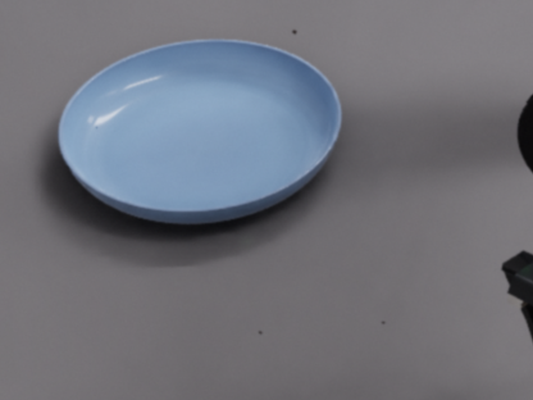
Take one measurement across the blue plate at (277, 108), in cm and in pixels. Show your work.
Physical span: about 19.7 cm
Edges: (60, 147), (341, 116)
Span in the image = sqrt((341 - 60)^2 + (147 - 116)^2) = 283 px
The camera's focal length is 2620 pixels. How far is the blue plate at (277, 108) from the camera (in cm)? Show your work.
Depth = focal length * physical span / span in the image = 2620 * 19.7 / 283 = 182.4 cm
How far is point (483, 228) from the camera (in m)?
1.78
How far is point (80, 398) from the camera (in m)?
1.66
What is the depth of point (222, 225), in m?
1.79
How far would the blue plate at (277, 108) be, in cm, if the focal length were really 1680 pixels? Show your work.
Depth = focal length * physical span / span in the image = 1680 * 19.7 / 283 = 116.9 cm
